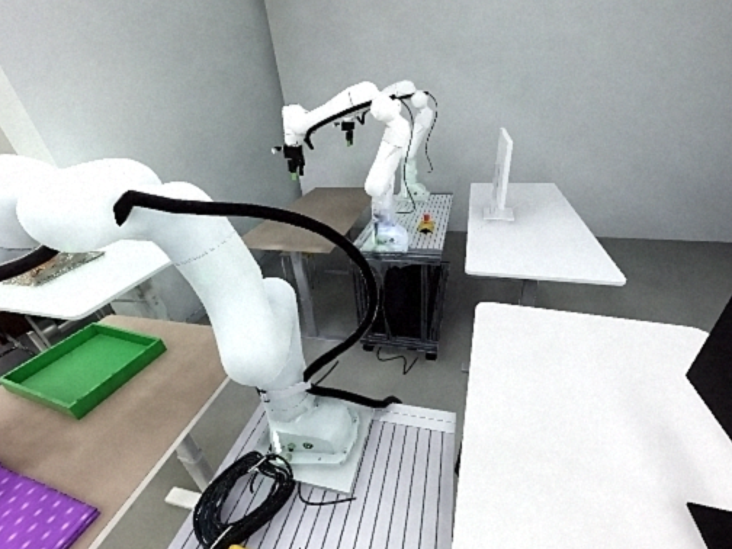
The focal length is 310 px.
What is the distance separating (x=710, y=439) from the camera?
0.582 metres

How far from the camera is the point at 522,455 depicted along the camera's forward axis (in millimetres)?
597

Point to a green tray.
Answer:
[70, 381]

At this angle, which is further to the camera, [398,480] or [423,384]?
[423,384]

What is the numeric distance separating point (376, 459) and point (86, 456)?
1.978 feet

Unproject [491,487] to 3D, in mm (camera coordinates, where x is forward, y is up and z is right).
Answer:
(557, -376, 226)

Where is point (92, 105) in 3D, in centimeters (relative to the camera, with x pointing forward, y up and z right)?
(173.8, 91.8, -147.0)

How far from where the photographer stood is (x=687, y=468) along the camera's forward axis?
21.49 inches

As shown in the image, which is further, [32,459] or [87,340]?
[87,340]

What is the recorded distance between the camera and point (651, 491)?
523mm

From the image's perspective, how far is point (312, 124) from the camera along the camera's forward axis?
140.6 centimetres

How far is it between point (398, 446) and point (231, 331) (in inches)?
19.61

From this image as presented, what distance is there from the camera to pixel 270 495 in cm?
66.9

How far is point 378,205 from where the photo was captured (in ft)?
5.151

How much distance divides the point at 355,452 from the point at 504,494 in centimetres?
33.2

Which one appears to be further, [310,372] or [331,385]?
[331,385]

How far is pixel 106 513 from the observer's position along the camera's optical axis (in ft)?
1.894

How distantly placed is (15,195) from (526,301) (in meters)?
1.642
